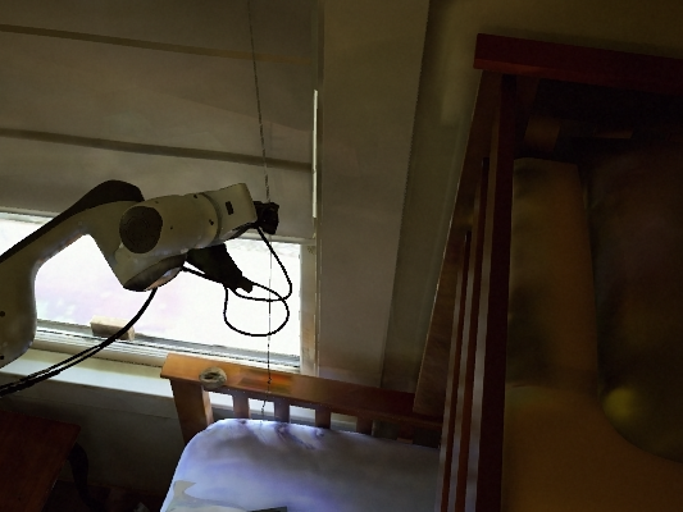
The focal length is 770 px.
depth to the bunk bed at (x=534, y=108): 1.07 metres.
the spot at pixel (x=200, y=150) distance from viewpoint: 1.36 metres.
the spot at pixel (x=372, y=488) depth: 1.68 metres.
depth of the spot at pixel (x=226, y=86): 1.24 metres.
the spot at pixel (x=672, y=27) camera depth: 1.07 metres.
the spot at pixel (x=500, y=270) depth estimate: 0.79 metres.
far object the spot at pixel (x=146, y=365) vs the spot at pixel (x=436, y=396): The spot at pixel (x=146, y=365).
